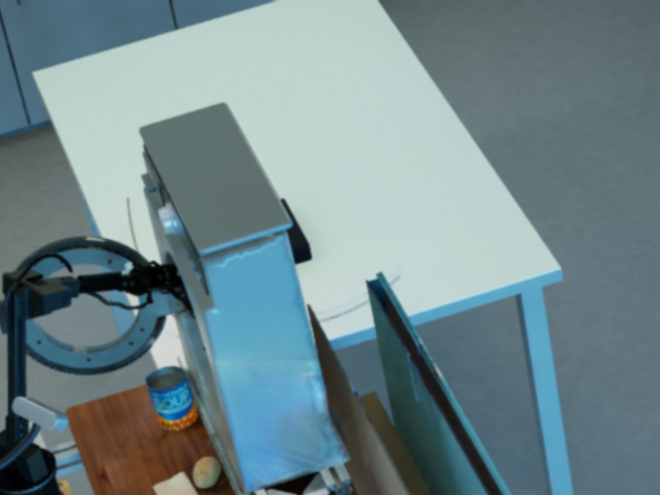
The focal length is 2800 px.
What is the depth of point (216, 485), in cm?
432.7
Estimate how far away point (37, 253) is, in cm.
432.6
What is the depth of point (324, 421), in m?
4.190
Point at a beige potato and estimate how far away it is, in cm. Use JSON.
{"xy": [208, 475], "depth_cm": 430.3}
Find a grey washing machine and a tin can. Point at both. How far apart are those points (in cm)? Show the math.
Grey washing machine: at (225, 280), depth ~ 400.1 cm
Tin can: at (180, 415), depth ~ 444.6 cm
Offset in the image plane ~ 21.6 cm
Depth offset = 444.6 - 400.1 = 44.5 cm
Straight-line distance = sqrt(offset in the image plane**2 + depth offset**2) = sqrt(21.6**2 + 44.5**2) = 49.5 cm
